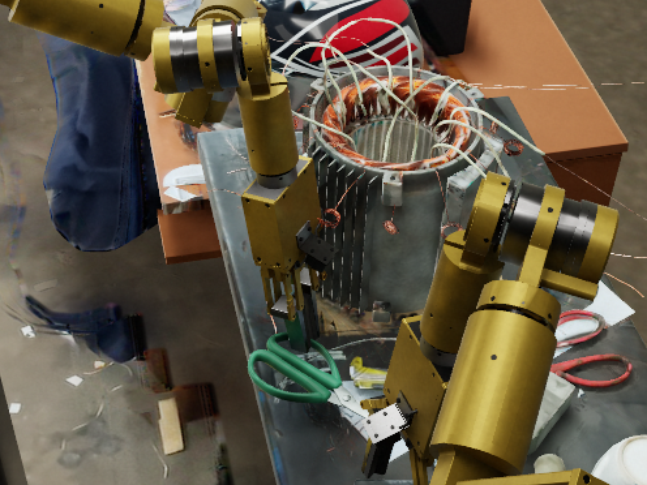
Query: Tell which is farther away: point column 487, row 475 or the green handled scissors at column 305, row 374.
a: point column 487, row 475 b: the green handled scissors at column 305, row 374
Result: b
Query: Distance, the red handled scissors at column 591, row 383 to point column 487, row 475?
a: 2.22 m b: 0.62 m c: 0.33 m d: 1.17 m
Result: b
Query: Quick one: depth of point column 290, row 320?
a: 1.30 m b: 0.87 m
Result: a
Query: Could you estimate how far the red handled scissors at column 591, row 383 is from the camera?
a: 2.96 m b: 1.40 m
Result: b
